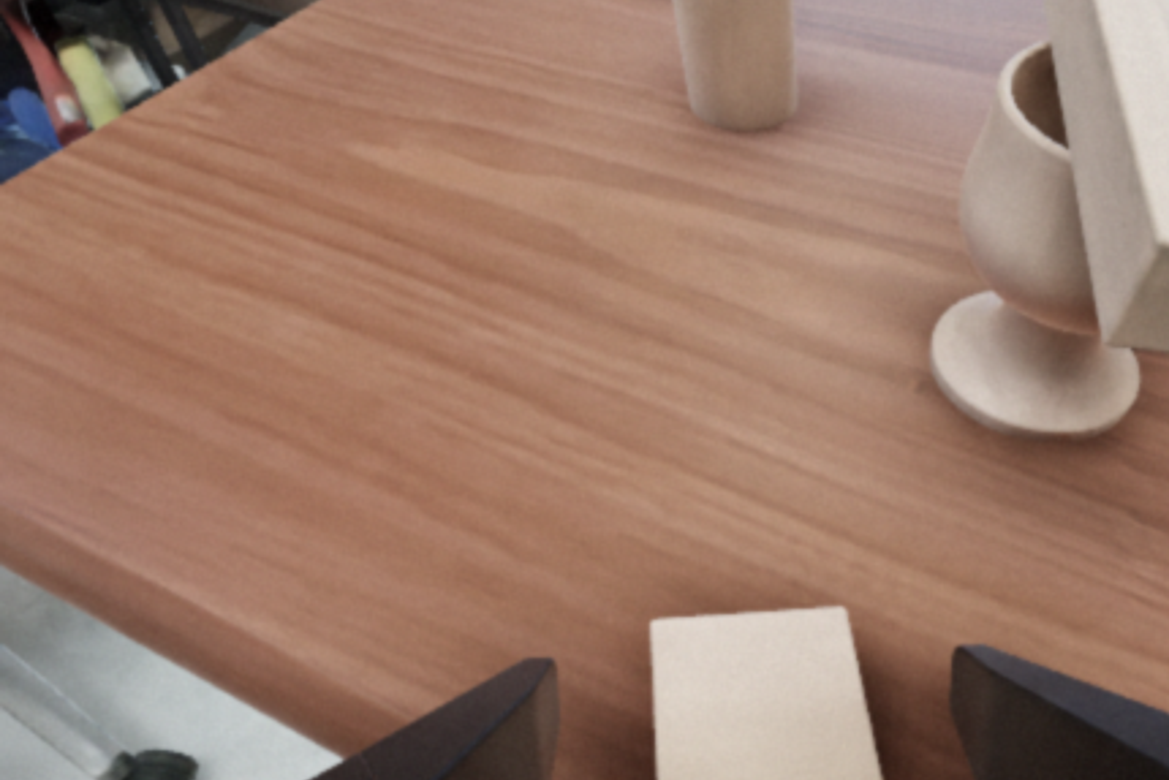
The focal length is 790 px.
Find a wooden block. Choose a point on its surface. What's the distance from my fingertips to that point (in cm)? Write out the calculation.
Where the fingertips would meet: pixel (755, 690), depth ~ 10.9 cm
Wooden block: pixel (751, 680), depth ~ 10.9 cm
Forward = object depth - fingertip depth = 10.9 - 10.9 = 0.0 cm
Right of the fingertips ~ 0.0 cm
Down from the fingertips ~ -0.1 cm
Distance = sqrt(forward**2 + right**2 + down**2) = sqrt(0.0**2 + 0.0**2 + (-0.1)**2) = 0.1 cm
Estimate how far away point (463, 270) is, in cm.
18.6
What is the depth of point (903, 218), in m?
0.20
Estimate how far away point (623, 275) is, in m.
0.18
